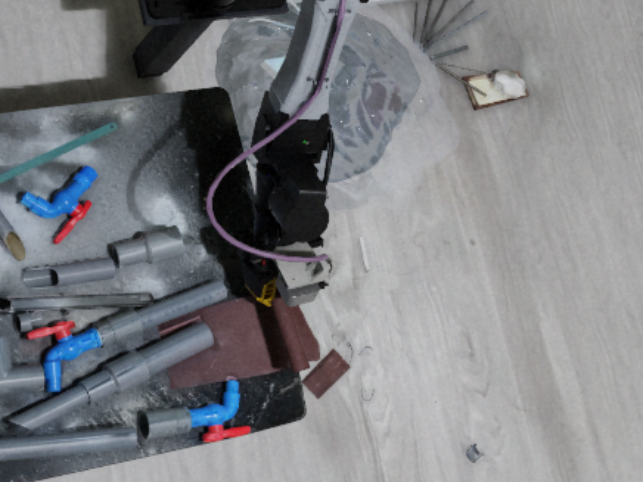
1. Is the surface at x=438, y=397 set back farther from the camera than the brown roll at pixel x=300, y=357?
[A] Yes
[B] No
A
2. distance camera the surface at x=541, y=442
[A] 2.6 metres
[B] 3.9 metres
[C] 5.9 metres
A
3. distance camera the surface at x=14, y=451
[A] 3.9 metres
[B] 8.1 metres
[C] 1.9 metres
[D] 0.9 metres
C
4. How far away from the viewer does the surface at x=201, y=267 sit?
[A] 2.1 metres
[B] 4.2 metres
A
